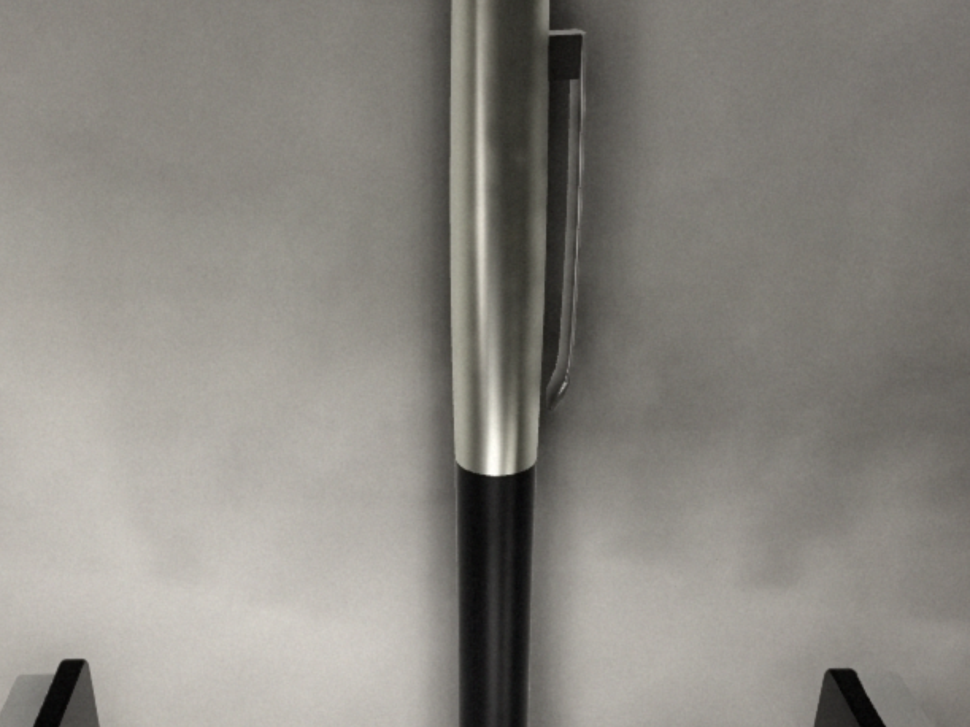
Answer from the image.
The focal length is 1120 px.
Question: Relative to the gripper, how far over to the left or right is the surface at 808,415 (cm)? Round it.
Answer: 4 centimeters right

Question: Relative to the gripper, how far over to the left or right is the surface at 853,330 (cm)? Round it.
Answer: 4 centimeters right

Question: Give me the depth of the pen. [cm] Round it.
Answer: 13 centimeters

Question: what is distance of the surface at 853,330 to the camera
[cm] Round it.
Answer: 12 centimeters

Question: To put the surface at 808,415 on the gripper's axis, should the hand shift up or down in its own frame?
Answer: up

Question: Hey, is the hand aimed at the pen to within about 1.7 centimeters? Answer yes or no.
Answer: yes

